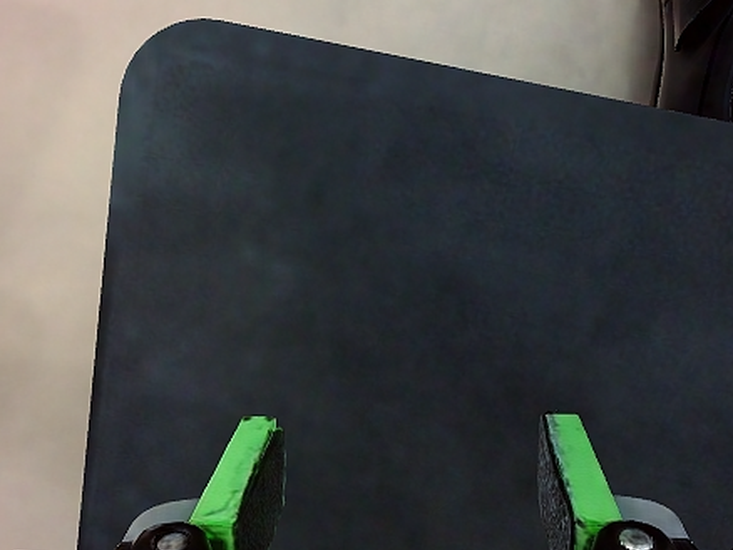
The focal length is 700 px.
point 613,156 side relative to gripper (left/right)	right
end effector lateral offset to point 405,360 (cm; use signs: + is right)	-0.3
point 613,156 vertical misalignment, end effector frame (cm; count up as positive)	+6.0
gripper-frame in-plane TCP move to point 181,49 (cm; use signs: + is right and up)	-6.0, +8.8
forward end effector travel left to point 405,360 (cm)	4.4
